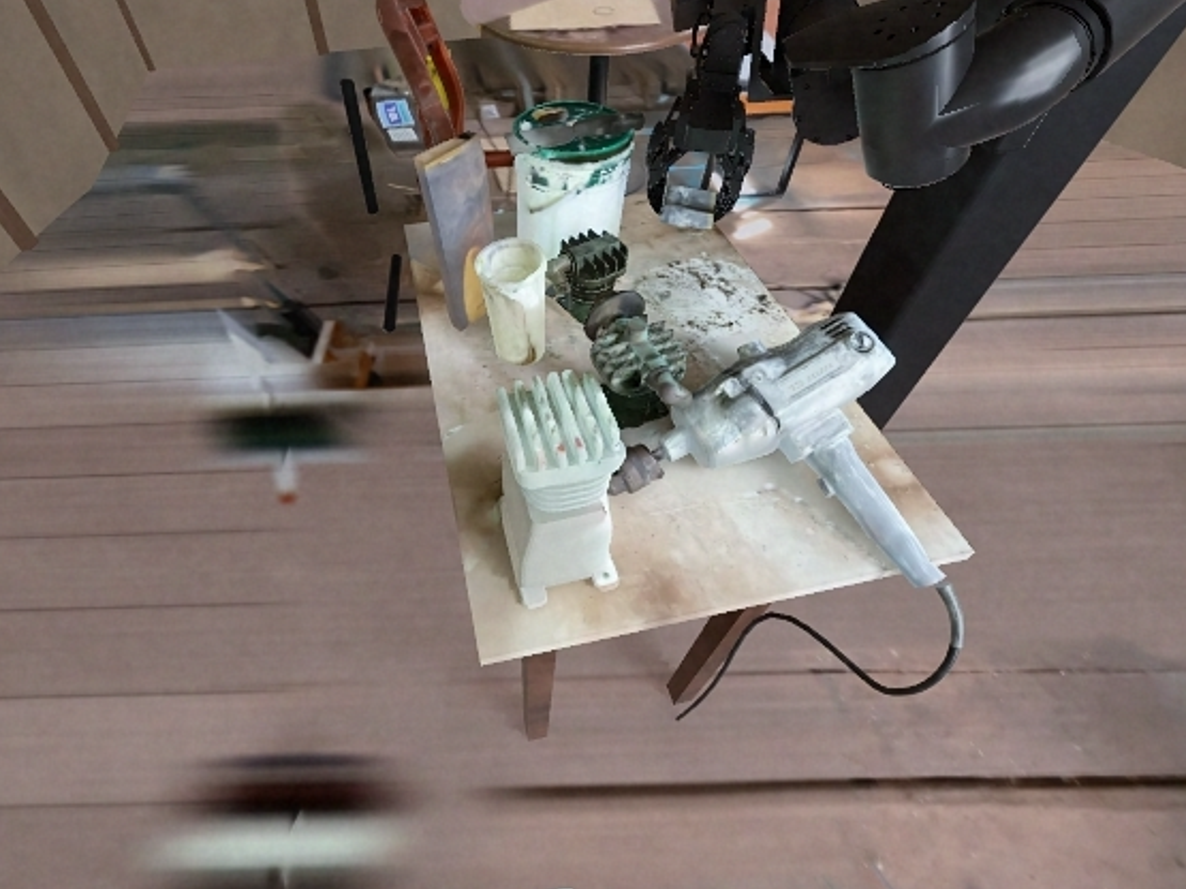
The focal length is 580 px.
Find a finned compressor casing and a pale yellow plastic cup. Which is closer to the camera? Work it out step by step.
Finned compressor casing: pixel (554, 528), depth ≈ 54.8 cm
Pale yellow plastic cup: pixel (522, 261), depth ≈ 81.1 cm
Depths: 54.8 < 81.1
Answer: finned compressor casing
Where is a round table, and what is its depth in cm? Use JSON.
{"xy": [582, 43], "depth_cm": 241.0}
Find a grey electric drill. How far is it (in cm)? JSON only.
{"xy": [753, 402], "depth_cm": 65.7}
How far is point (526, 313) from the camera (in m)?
0.784
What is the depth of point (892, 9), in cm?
43.9
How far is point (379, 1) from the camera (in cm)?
124.7
